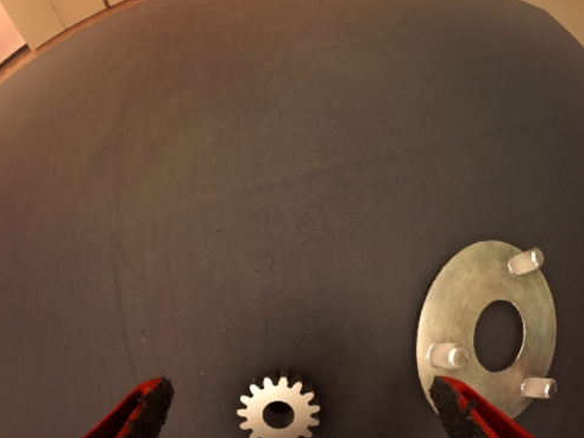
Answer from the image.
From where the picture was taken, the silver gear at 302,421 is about one hundred twelve millimetres away.
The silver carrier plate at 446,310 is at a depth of one hundred forty-eight millimetres.
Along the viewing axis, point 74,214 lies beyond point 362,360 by thirty-five millimetres.
